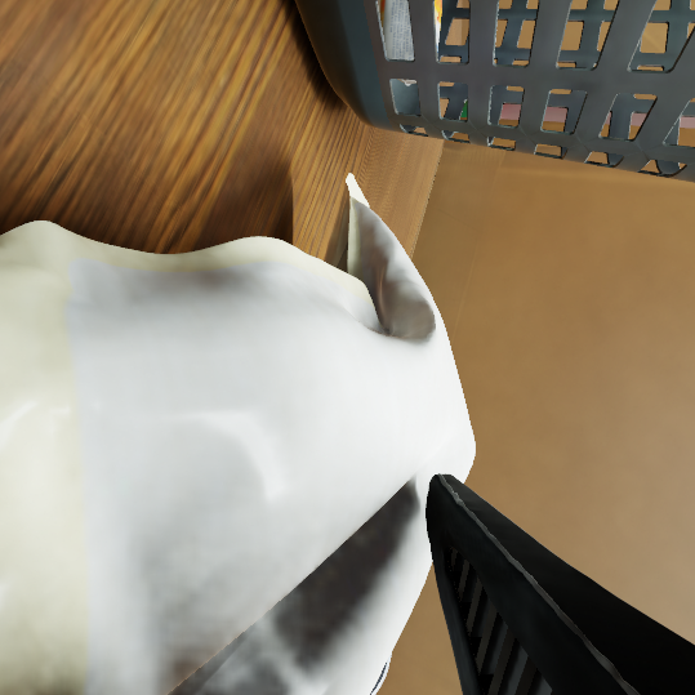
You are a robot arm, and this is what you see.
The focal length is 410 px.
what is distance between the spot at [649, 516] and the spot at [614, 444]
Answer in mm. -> 65
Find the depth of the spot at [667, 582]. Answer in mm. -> 402
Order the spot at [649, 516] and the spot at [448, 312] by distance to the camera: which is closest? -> spot at [649, 516]
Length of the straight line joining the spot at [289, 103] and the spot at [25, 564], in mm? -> 211
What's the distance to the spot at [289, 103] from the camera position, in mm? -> 192
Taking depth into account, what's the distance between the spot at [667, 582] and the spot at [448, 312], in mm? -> 313
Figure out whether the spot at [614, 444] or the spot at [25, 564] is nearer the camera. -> spot at [25, 564]
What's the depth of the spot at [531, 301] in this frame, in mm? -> 497
